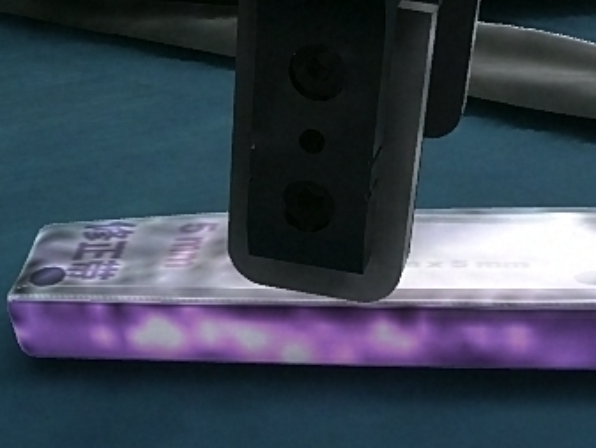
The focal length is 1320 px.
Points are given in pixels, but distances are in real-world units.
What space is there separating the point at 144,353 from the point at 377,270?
0.165ft

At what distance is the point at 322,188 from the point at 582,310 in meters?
0.046

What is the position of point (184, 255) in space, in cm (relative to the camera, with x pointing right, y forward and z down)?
(-1.7, 20.5, 0.5)

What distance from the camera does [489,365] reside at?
0.606 feet

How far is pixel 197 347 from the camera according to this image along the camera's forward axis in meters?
0.195

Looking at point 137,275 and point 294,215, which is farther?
point 137,275

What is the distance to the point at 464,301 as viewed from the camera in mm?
182

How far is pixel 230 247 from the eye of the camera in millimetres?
165

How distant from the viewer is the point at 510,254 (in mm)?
193

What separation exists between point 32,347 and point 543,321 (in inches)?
3.05

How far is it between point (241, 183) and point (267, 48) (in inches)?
0.83

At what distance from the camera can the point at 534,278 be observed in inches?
7.27

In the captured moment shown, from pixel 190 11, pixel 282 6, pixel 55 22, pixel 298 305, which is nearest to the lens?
pixel 282 6

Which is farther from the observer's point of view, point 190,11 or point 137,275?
point 190,11

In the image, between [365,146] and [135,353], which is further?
[135,353]

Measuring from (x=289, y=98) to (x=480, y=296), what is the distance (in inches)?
1.93

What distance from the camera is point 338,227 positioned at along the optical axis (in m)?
0.153

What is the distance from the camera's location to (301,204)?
156mm

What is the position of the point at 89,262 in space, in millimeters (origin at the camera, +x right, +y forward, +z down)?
(-32, 206, 6)

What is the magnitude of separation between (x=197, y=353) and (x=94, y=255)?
25 millimetres

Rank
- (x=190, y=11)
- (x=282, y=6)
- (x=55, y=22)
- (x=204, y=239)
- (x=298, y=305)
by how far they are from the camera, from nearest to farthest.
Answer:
(x=282, y=6), (x=298, y=305), (x=204, y=239), (x=190, y=11), (x=55, y=22)

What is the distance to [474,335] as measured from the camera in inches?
7.18

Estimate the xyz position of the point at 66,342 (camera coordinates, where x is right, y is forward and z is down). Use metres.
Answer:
(-0.035, 0.200, 0.018)
